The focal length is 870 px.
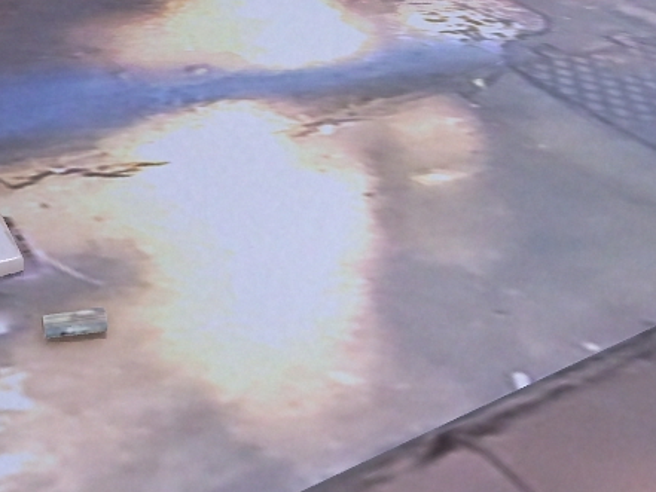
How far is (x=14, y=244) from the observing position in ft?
1.948

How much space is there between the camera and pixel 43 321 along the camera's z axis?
53.8 cm

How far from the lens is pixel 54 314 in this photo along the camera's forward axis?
54.5 cm

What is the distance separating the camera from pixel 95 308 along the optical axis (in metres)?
0.556

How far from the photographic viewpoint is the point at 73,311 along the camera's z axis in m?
0.551
